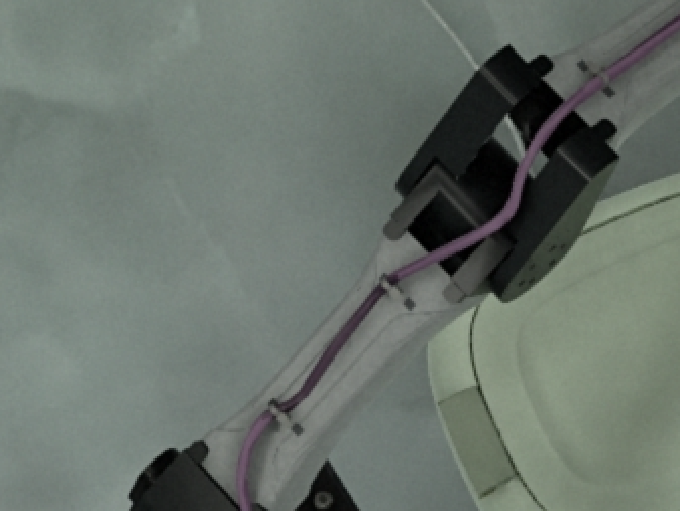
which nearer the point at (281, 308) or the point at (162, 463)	The point at (162, 463).
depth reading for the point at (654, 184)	2.30 meters.
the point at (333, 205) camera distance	2.73 meters.
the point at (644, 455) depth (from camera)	2.24 meters.
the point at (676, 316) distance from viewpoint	2.26 meters.
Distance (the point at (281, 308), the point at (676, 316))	0.52 meters.
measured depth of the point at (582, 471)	2.25 meters.
